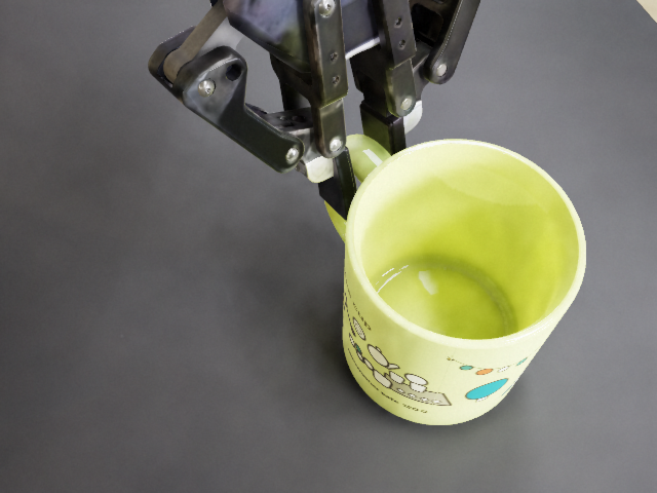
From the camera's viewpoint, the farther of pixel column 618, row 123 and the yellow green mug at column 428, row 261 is pixel column 618, row 123.
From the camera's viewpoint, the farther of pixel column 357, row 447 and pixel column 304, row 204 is pixel column 304, row 204.
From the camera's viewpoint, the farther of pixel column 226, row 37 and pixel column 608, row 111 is pixel column 608, row 111.
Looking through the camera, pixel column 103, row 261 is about 395 mm away.
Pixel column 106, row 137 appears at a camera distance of 442 mm.
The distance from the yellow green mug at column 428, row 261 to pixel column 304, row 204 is 78 mm.
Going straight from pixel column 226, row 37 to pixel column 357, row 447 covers 183 mm.
